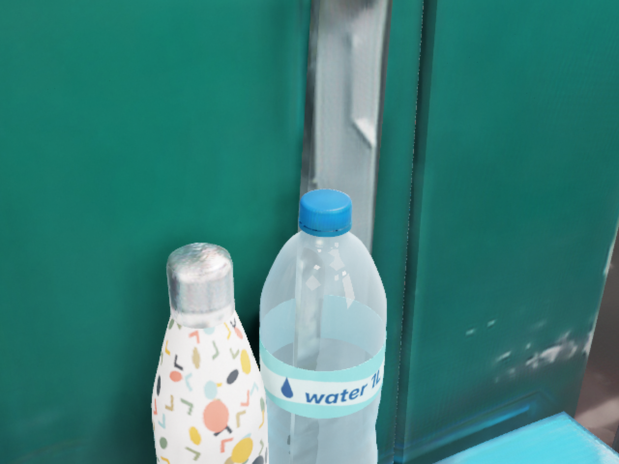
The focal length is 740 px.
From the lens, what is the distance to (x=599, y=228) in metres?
0.641

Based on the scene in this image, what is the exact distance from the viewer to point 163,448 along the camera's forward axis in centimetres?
43.2

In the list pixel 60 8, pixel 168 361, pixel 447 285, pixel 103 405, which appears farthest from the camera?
pixel 447 285

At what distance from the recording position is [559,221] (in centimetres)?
60.7

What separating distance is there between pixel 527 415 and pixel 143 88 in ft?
1.705

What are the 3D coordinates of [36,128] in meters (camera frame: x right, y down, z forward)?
(-0.132, -0.050, 0.360)

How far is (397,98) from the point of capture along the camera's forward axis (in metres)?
0.465

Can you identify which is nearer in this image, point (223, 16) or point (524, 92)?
point (223, 16)

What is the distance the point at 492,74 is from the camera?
49.7 centimetres

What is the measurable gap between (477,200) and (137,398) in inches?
10.92

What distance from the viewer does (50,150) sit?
369 mm

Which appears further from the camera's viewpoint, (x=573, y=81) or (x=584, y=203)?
(x=584, y=203)

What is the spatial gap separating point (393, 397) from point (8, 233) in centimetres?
34.1

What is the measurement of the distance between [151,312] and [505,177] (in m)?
0.279

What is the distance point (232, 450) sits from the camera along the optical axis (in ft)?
1.396

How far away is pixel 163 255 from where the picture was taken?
429 mm

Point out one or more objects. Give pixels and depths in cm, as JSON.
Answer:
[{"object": "patterned bottle", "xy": [222, 389], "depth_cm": 41.0}]

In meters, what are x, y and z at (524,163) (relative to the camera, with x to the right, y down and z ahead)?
(0.163, -0.052, 0.553)
